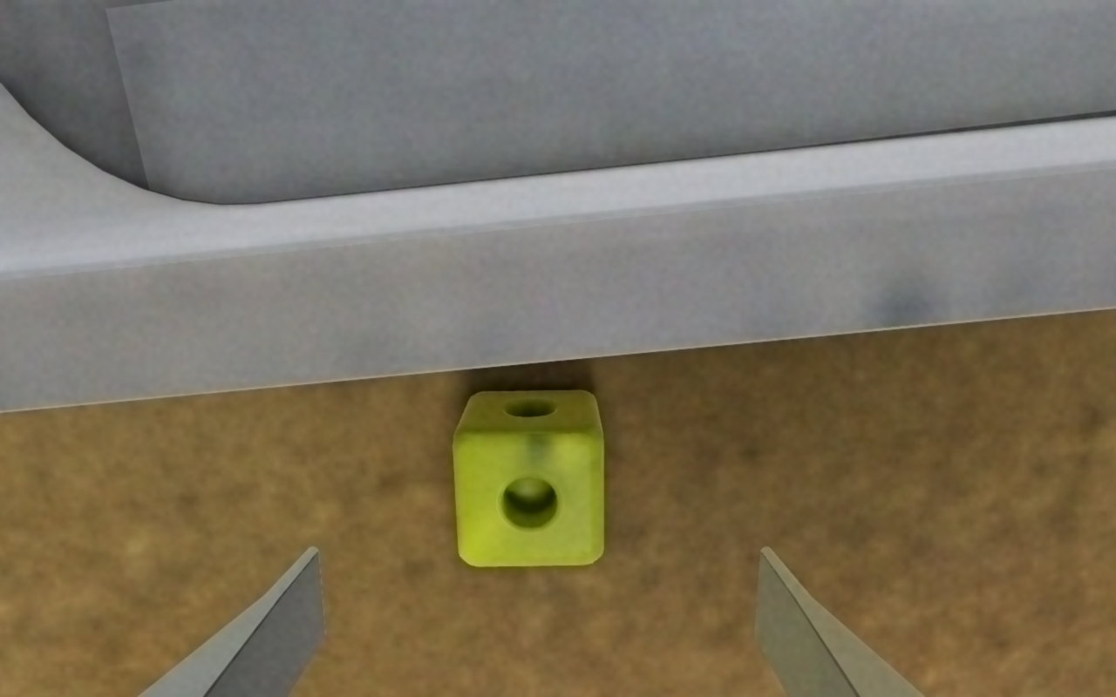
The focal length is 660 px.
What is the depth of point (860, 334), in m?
0.171
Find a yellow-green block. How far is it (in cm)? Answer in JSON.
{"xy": [512, 471], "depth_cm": 14.4}
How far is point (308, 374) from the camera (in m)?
0.068
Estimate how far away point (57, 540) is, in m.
0.183
